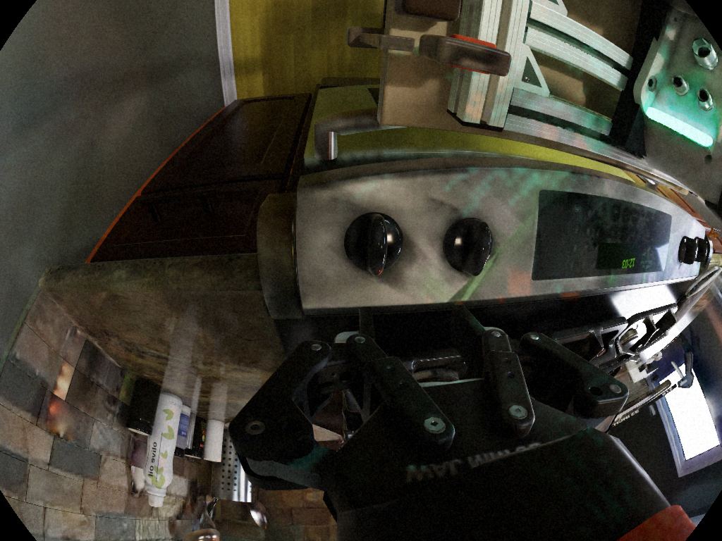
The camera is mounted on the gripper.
In the real world, how wide is the stove knob @ (381, 241)?
(A) 2.8 inches
(B) 1.8 inches
(C) 4.3 inches
B
Which is nearer to the camera, would you say: the white shaker @ (213, 432) or the grate @ (561, 338)?
(A) the grate
(B) the white shaker
A
Who's farther from the camera here, the stove knob @ (381, 241) or the white bottle @ (160, 456)?
(A) the white bottle
(B) the stove knob
A
